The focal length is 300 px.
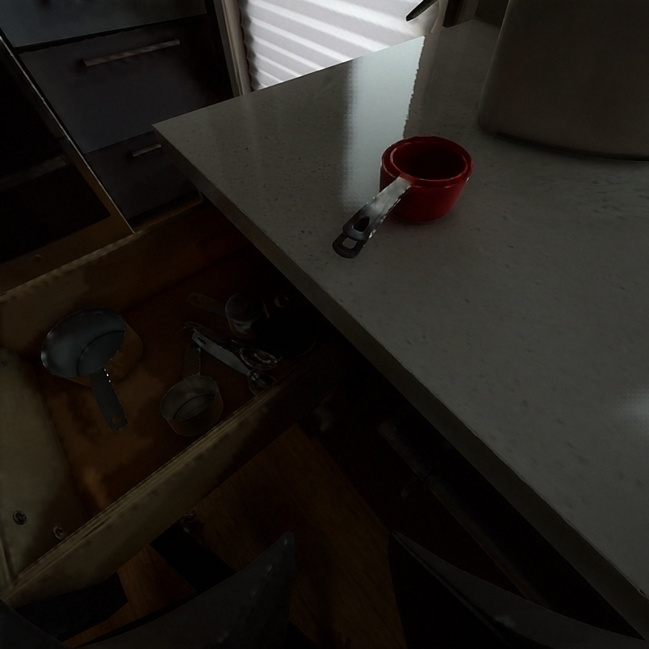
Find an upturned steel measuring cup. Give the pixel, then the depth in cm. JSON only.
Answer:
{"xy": [248, 310], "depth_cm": 35.8}

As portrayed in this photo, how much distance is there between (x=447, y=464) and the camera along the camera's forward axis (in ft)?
0.856

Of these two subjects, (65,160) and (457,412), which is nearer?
(457,412)

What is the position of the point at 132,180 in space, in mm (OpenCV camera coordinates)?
(-862, -648, 1352)

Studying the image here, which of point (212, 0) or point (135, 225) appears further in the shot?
point (135, 225)

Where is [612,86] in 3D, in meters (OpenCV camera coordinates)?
(0.254, -0.210, 0.265)

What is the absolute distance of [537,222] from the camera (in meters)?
0.265

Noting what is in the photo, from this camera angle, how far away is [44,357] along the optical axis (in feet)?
1.025

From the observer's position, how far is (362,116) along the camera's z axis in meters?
0.363

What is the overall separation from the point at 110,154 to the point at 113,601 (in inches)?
60.02

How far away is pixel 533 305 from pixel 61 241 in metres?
1.674

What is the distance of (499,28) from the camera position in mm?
535

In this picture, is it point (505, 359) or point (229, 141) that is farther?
point (229, 141)

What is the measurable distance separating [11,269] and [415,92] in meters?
1.606

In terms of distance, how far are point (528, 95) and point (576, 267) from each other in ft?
0.622

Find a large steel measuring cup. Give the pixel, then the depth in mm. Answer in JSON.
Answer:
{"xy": [107, 343], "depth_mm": 372}

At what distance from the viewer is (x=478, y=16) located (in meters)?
0.554

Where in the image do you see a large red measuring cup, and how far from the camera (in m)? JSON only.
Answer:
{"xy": [428, 198], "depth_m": 0.235}

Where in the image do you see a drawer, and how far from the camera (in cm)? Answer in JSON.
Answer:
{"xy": [108, 109], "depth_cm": 114.4}

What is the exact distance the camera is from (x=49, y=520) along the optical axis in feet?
0.780

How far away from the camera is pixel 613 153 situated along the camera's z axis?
1.015 feet

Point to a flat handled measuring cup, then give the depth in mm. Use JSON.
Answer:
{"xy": [187, 414], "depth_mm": 320}
